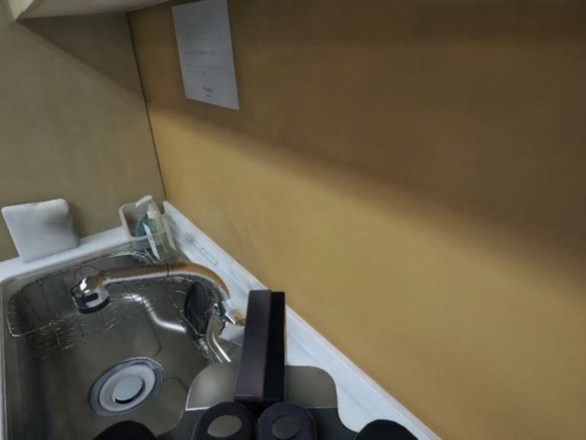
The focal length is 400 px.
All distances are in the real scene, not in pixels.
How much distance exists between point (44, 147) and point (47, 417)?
78.4cm

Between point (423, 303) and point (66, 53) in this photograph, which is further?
point (66, 53)

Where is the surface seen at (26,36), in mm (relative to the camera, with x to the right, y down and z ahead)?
(-760, -523, 1133)

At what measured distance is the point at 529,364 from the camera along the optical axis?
17.29 inches

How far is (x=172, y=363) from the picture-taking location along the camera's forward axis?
1.110 meters

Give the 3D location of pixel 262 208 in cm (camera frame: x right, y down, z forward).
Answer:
(-6.6, -2.4, 87.3)

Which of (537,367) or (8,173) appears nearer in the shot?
(537,367)

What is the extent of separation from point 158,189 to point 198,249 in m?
0.371

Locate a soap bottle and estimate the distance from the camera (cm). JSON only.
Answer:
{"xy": [159, 229], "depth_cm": 121.4}

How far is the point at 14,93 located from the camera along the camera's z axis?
115.9 cm

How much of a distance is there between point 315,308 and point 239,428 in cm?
74.5

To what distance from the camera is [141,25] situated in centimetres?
118.4

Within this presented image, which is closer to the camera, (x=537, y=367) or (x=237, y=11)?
(x=537, y=367)

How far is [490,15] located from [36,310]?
135.6cm

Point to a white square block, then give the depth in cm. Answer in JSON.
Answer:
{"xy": [59, 229], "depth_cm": 128.6}

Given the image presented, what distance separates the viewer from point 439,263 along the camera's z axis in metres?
0.504

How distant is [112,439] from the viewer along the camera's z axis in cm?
7.7

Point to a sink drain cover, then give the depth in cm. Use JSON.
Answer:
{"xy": [140, 389], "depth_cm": 105.3}

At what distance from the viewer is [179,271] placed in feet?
2.516

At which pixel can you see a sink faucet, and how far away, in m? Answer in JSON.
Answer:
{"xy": [226, 308], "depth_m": 0.856}

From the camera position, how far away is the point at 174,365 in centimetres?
110.4
